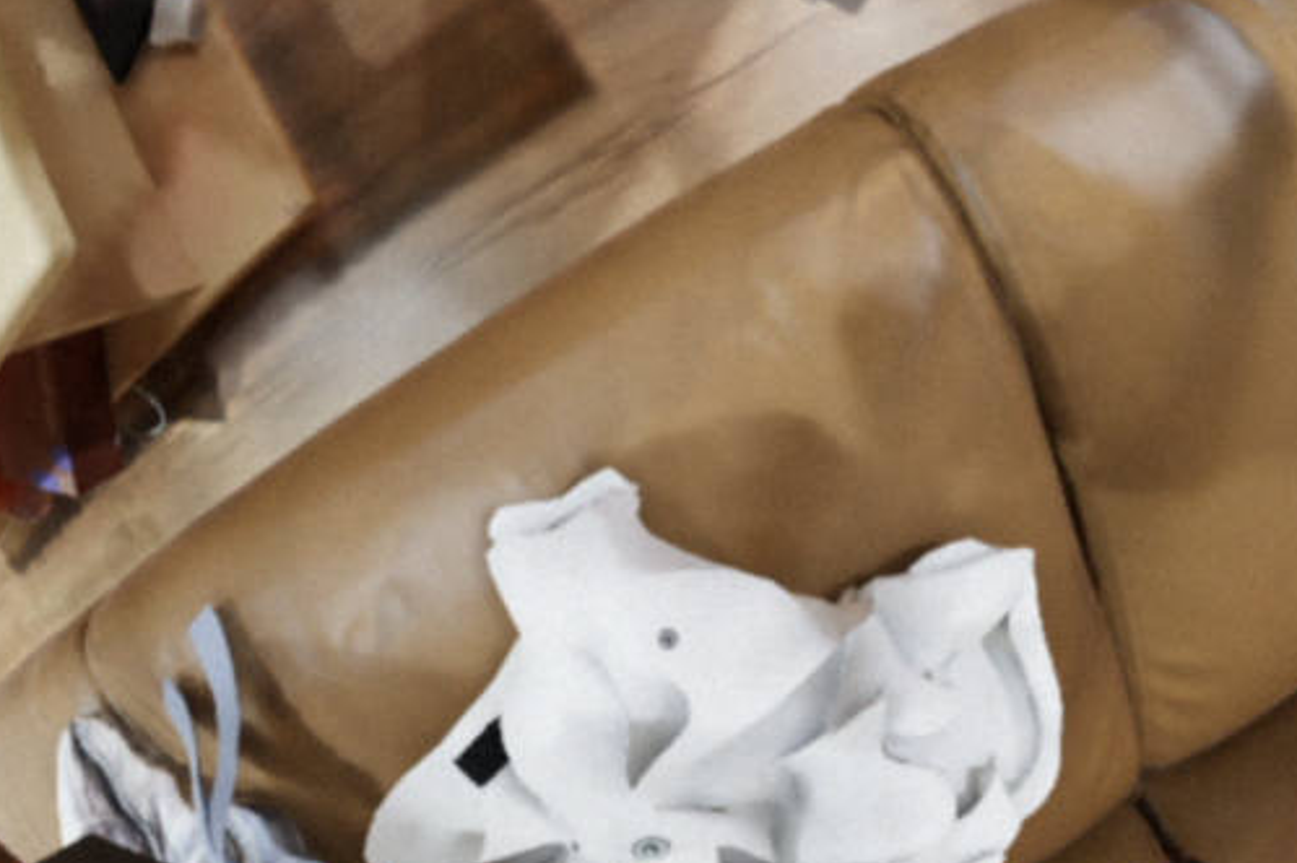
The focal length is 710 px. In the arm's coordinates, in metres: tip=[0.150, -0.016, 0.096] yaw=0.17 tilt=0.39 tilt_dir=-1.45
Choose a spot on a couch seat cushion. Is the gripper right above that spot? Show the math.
Couch seat cushion: at (1181, 305)
Going straight down, the gripper lands at: (652, 683)
Offset right in the image ≈ 0.219 m
Offset up in the image ≈ 0.110 m
Image right, in the arm's axes = (cos(yaw), sin(yaw)) = (cos(0.17), sin(0.17)) = (0.986, 0.169)
Image up, in the arm's axes = (-sin(yaw), cos(yaw)) = (-0.169, 0.986)
Move = offset right × image right + offset up × image up = 0.219 × (0.986, 0.169) + 0.110 × (-0.169, 0.986) = (0.197, 0.145) m
Target = tip + move = (0.150, -0.016) + (0.197, 0.145) = (0.347, 0.129) m
Length of the move = √(0.197² + 0.145²) = 0.245 m
Lined up (within 0.02 m)? 0.245 ≥ 0.02, so no
